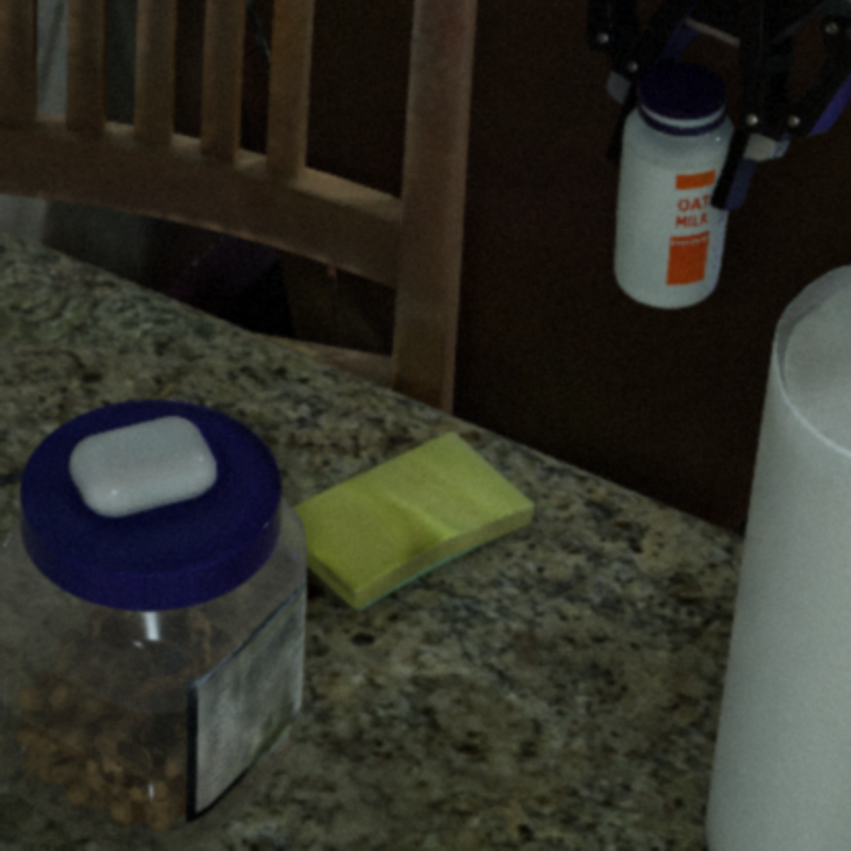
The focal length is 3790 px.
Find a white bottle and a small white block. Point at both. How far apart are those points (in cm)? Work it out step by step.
White bottle: pixel (654, 159), depth ≈ 163.0 cm
Small white block: pixel (110, 462), depth ≈ 162.3 cm
Offset across the image ≈ 26.7 cm
Depth offset = 163.0 - 162.3 = 0.7 cm
Straight-line distance = √(offset across the image² + depth offset²) = √(26.7² + 0.7²) = 26.7 cm
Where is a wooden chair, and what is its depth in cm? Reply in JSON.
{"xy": [235, 182], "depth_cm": 247.9}
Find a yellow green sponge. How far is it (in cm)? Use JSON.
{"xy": [390, 542], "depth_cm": 184.6}
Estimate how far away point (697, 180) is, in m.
1.635
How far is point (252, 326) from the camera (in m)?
3.444
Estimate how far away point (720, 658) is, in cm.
183.4
